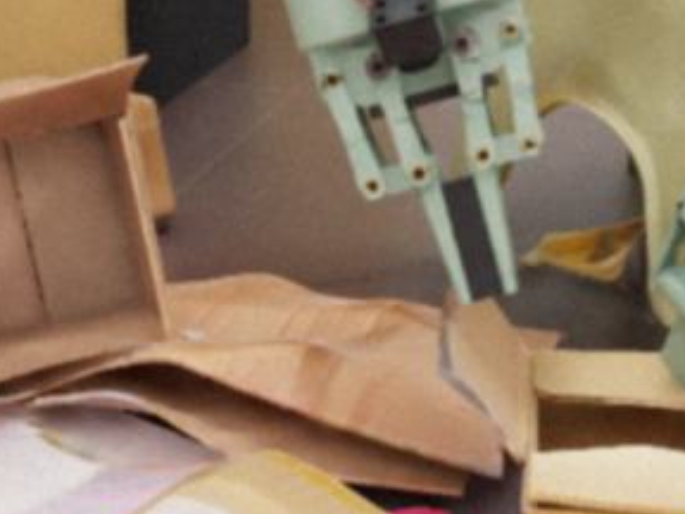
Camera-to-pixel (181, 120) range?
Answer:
167.8 centimeters
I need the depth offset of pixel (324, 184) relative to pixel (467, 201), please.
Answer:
76.2 centimeters
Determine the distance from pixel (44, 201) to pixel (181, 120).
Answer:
60.7 centimeters
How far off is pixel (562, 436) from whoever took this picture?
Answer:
86.5 centimeters
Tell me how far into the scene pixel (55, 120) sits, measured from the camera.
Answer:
101.7 centimeters
